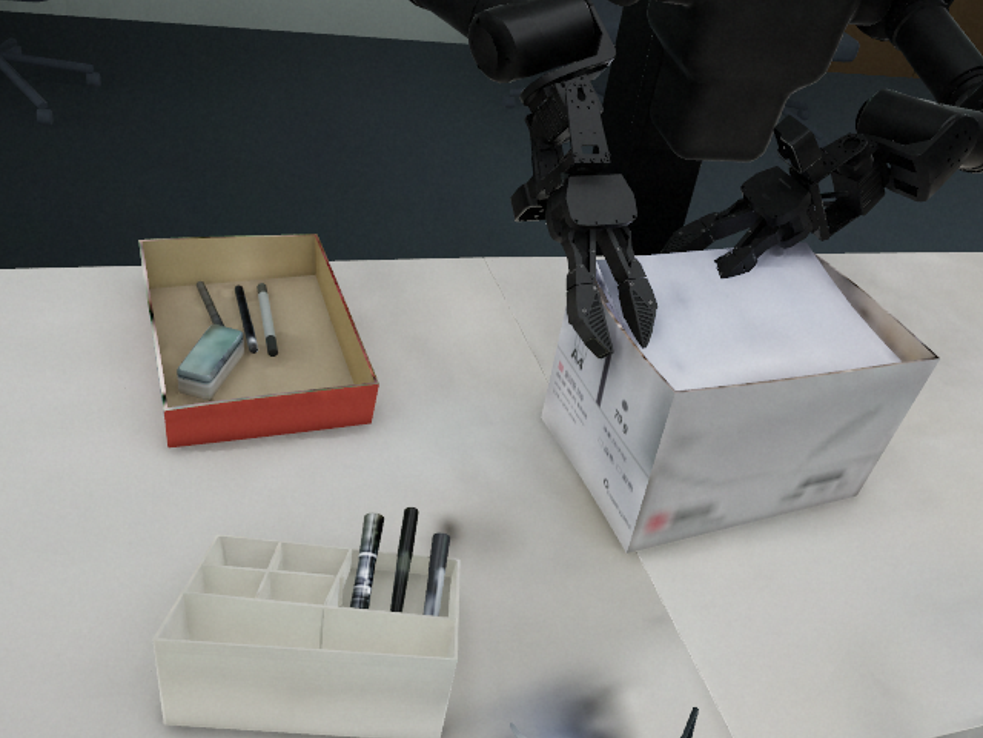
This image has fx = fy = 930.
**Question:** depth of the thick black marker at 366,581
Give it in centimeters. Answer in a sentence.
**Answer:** In camera coordinates, the thick black marker at 366,581 has a depth of 83.2 centimeters.

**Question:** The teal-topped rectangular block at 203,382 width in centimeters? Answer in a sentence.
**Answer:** Side to side, the width of the teal-topped rectangular block at 203,382 is about 5.1 centimeters.

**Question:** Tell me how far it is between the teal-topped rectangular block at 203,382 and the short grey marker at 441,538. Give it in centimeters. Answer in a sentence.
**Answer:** The short grey marker at 441,538 lies at a distance from the teal-topped rectangular block at 203,382 of about 37.5 centimeters.

